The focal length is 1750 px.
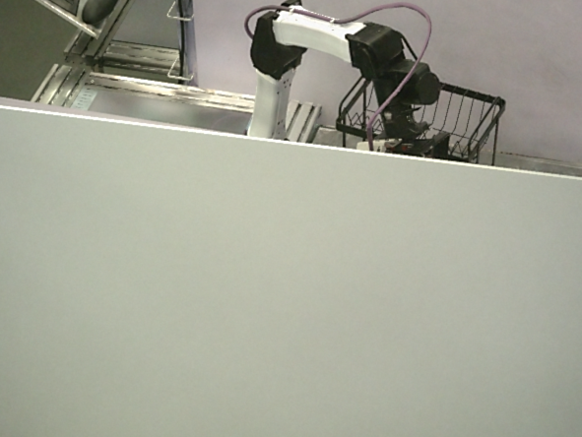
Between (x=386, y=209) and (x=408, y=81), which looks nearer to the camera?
(x=386, y=209)

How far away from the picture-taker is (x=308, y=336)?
90.33 inches

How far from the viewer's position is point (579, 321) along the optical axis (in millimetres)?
2171

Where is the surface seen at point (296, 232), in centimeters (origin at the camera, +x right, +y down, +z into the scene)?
(0.7, 1.8, 218.1)

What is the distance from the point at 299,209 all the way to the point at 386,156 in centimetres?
14.6

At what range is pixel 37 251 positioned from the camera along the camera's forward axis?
2.305 meters

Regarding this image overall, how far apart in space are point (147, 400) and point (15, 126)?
0.481m

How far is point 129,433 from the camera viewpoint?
2503 mm

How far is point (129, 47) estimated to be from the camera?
3.873 m

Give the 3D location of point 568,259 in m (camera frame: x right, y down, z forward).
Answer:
(0.336, 0.049, 2.110)

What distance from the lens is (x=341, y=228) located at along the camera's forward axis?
2.160m

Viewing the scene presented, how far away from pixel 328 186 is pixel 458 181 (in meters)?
0.161

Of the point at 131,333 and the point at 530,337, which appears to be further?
the point at 131,333

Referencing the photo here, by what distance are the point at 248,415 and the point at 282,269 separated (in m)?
0.290

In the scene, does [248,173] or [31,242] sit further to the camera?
[31,242]

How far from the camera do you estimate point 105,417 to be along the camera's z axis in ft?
8.176

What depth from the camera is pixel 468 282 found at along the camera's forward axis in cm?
217.1
